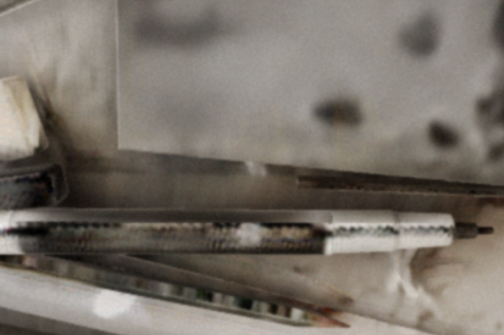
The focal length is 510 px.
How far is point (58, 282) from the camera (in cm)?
16.5
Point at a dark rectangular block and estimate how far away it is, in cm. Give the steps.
Position in the image: (38, 184)
Edges: (17, 168), (23, 209)
Size in the image = sqrt((23 - 17)^2 + (209 - 168)^2) = 41 px
Physical size ≈ 1.2 cm
Distance from the camera = focal length * physical size / size in the image = 510 * 1.2 / 41 = 14.9 cm
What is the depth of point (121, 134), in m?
0.131
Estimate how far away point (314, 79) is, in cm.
12.6
